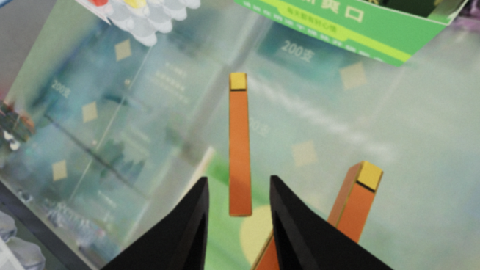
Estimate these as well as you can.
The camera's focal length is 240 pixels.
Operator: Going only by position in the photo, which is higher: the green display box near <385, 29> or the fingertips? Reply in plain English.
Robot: The green display box near <385, 29> is higher in the photo.
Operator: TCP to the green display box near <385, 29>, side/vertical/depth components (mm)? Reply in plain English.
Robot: The fingertips need to go 92 millimeters to the right, 61 millimeters up and 70 millimeters forward.
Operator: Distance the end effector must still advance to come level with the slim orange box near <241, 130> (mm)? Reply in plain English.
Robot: That'd be 29 millimeters.
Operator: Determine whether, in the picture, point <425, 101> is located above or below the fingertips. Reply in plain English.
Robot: Point <425, 101> appears above the fingertips in the picture.
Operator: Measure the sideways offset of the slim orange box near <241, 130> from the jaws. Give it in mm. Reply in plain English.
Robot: It comes to 2 millimeters to the right.
